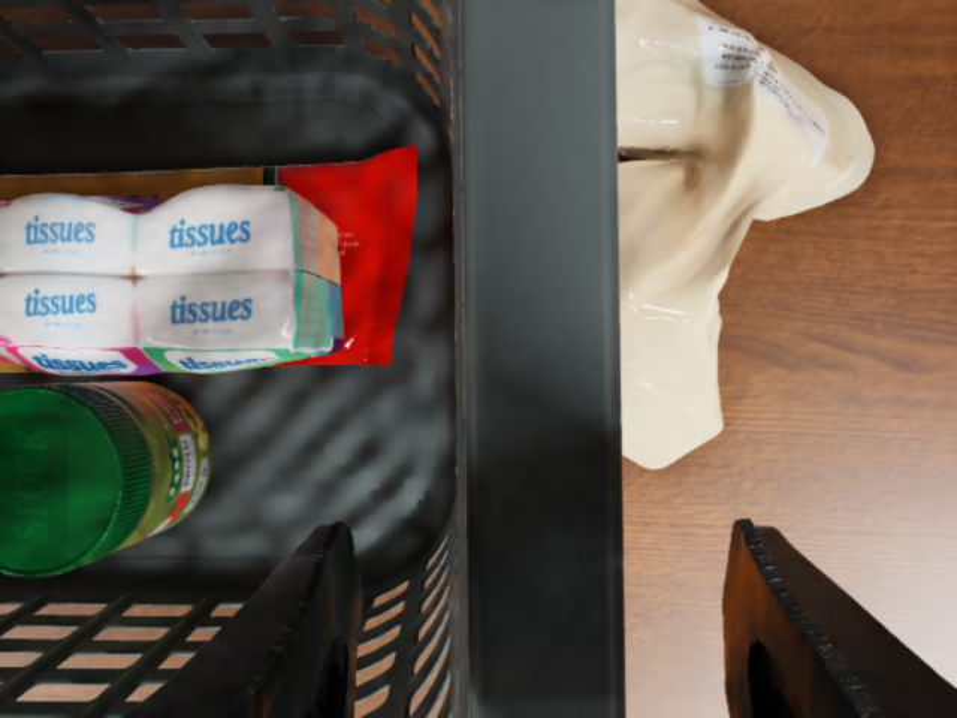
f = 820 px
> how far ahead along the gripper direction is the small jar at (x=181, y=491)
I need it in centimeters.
about 17.9 centimeters
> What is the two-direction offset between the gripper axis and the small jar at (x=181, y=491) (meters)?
0.134 meters to the left / 0.139 meters down
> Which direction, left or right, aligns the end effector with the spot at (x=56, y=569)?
left
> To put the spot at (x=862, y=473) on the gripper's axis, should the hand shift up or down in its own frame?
down
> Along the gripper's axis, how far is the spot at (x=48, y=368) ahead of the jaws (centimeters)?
about 16.5 centimeters
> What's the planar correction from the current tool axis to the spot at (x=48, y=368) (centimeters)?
16.4 centimeters to the left / 7.5 centimeters down
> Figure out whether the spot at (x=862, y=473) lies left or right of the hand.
right
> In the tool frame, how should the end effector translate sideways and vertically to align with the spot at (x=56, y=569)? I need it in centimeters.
15.8 centimeters to the left / 13.1 centimeters down
